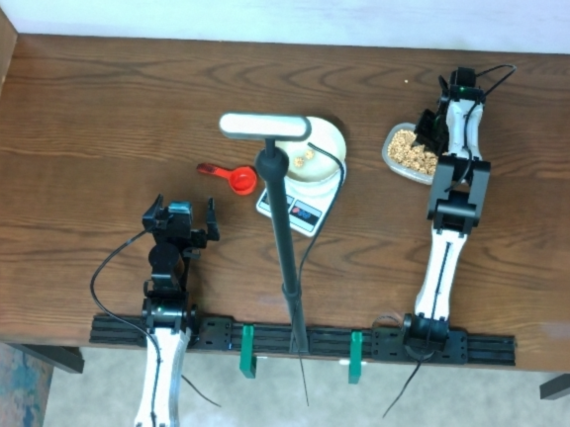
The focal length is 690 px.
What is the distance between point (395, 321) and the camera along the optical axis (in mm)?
1493

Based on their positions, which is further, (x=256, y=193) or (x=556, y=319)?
(x=256, y=193)

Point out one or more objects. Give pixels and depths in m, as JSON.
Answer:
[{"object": "red scoop", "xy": [238, 183], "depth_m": 1.634}]

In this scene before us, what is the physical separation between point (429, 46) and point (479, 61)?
131mm

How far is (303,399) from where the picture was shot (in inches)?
85.10

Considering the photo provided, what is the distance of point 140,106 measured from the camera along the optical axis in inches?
68.13

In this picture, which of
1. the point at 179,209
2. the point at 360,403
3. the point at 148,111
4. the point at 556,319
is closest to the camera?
the point at 179,209

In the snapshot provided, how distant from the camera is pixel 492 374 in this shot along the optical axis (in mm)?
2158

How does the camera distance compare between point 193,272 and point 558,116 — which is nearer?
point 193,272

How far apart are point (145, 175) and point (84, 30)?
44.8cm

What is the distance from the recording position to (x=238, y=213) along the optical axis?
160.9 centimetres

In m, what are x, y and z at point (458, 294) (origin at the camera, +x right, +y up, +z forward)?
(0.385, -0.179, 1.508)

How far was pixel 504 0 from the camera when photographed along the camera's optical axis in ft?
5.120

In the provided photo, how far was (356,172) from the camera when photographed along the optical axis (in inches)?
64.25

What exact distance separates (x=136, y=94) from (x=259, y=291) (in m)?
0.606

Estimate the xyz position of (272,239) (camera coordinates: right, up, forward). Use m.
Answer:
(-0.028, -0.060, 1.580)

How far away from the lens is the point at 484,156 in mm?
1630

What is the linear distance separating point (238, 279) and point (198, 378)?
0.777 m
